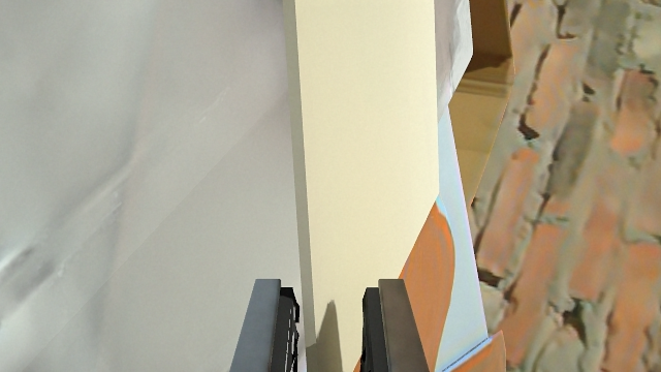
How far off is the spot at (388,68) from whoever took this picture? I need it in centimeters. 17.4 centimeters.
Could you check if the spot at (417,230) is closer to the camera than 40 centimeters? Yep.
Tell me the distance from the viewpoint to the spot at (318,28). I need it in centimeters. 11.0 centimeters.
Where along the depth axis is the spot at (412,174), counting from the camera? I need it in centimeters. 21.4 centimeters.
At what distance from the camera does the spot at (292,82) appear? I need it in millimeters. 100 millimeters.
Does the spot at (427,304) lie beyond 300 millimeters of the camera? Yep.
